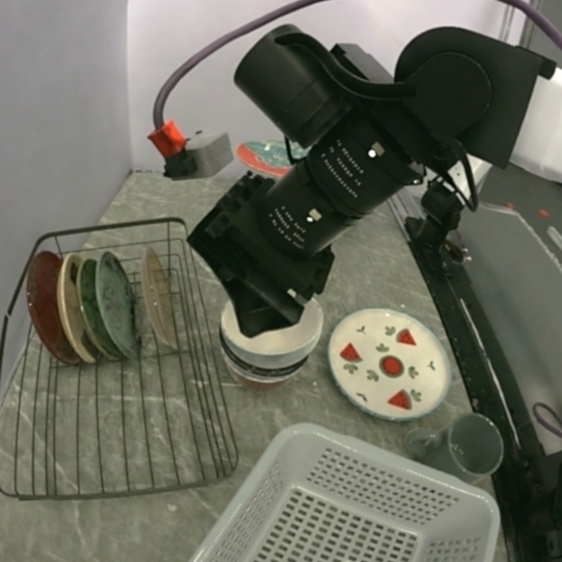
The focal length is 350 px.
Relative to the camera, the dark wire dish rack near (138, 492) sits at a depth of 246 millimetres.
Along the camera's viewing axis, the light grey plastic bin near (286, 450) is 323 millimetres out.
Depth-wise, the white plate near (395, 344) exceeds the grey green mug near (481, 440) by 159 millimetres.
A string stretched from the white plate near (395, 344) to the grey green mug near (481, 440) would measure 211 millimetres.
Given the spot at pixel (25, 560) and the spot at pixel (529, 422), the farther one from the lens is the spot at pixel (529, 422).
